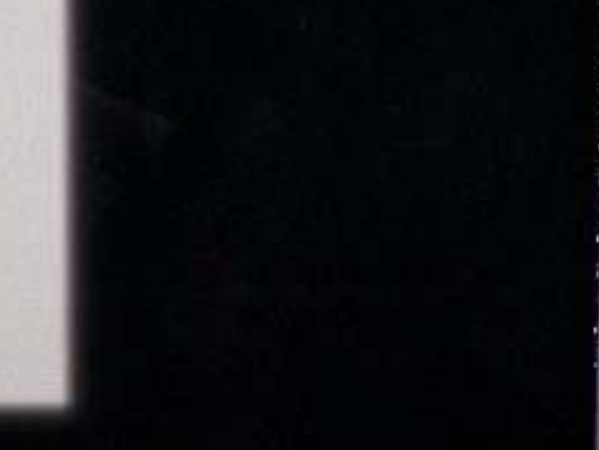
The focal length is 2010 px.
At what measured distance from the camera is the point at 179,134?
6.93 inches

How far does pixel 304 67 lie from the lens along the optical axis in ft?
0.575

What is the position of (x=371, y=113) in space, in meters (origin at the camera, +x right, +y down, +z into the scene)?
(0.006, -0.010, 0.176)

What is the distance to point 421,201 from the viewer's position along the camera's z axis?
0.177 metres

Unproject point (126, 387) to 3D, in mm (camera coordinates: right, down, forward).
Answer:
(-15, 15, 180)

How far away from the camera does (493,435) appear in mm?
180

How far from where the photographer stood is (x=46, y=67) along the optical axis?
6.90 inches

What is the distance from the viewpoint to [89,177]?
0.177 metres

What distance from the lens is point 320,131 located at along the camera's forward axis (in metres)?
0.176

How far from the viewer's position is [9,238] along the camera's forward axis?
177mm

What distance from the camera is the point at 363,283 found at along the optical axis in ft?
0.584

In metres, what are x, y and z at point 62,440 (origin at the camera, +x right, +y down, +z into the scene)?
(-0.021, 0.019, 0.180)

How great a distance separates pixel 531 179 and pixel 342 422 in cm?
2.7
